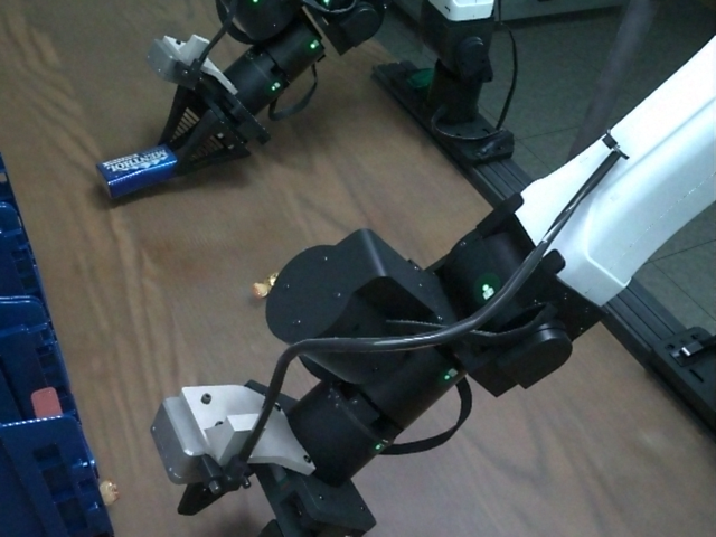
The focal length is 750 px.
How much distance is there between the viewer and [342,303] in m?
0.364

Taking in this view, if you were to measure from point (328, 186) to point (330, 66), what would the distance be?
0.276 metres

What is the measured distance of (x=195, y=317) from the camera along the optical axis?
684 mm

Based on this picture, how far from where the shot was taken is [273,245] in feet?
2.519

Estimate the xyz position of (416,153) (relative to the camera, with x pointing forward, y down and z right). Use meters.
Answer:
(0.922, -0.142, 0.073)

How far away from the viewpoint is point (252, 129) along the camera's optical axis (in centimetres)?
76.8

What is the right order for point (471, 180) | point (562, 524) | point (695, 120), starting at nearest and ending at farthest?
point (695, 120) < point (562, 524) < point (471, 180)

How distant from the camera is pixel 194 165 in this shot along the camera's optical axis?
787 millimetres

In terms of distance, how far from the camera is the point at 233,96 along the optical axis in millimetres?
748

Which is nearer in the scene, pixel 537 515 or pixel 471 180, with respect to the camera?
pixel 537 515

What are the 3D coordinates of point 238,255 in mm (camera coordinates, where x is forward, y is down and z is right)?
(750, -13, -120)

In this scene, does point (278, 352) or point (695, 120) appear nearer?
point (695, 120)

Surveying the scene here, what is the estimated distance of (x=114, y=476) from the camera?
0.561 metres

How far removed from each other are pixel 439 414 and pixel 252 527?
0.187m

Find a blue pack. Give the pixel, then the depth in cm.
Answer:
(153, 163), 77.5 cm

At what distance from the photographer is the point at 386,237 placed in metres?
0.800

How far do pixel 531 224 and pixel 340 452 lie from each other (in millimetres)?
169

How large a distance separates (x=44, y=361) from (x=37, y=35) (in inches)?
26.06
